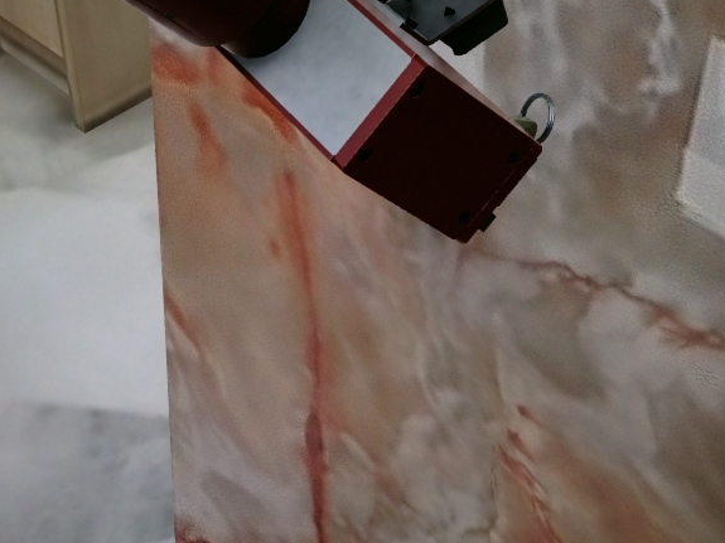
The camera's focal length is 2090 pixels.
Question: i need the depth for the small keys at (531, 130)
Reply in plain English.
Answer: About 79.3 cm.

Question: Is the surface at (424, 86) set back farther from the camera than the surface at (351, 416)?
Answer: No

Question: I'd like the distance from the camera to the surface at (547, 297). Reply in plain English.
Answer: Looks like 104.9 cm.

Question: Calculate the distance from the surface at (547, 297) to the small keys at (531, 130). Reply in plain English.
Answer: The distance is about 26.5 cm.

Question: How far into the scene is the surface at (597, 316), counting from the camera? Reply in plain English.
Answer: Approximately 102.7 cm.

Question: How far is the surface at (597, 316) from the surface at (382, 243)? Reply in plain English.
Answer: Estimated: 15.1 cm.

